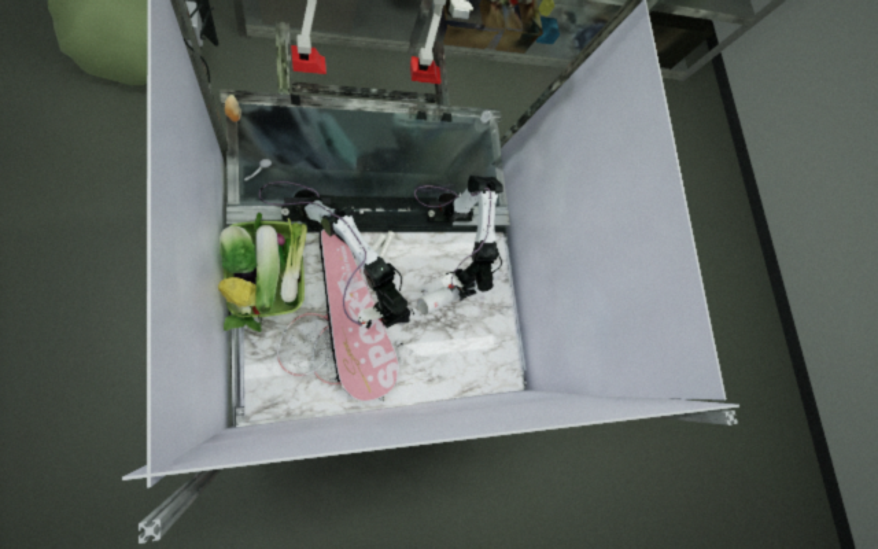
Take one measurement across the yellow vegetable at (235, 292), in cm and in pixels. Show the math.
True size ≈ 11.5 cm
Edge pixels: (219, 292), (254, 292)
Size in pixels = 254 - 219 = 35 px
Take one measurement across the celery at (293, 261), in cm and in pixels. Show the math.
True size ≈ 30.4 cm
Edge pixels: (289, 301), (297, 223)
Size in pixels = √((297 - 289)² + (301 - 223)²) = 78 px
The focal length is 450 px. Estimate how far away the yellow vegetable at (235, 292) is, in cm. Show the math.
Distance = focal length × true size / size in pixels = 450 × 11.5 / 35 = 147.9 cm
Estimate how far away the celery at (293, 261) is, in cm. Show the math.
Distance = focal length × true size / size in pixels = 450 × 30.4 / 78 = 175.4 cm
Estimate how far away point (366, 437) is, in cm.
100.1
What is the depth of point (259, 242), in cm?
162.8
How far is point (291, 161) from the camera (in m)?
1.877
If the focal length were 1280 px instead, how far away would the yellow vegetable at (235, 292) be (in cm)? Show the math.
Distance = focal length × true size / size in pixels = 1280 × 11.5 / 35 = 420.6 cm
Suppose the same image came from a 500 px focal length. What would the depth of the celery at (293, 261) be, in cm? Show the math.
Distance = focal length × true size / size in pixels = 500 × 30.4 / 78 = 194.9 cm
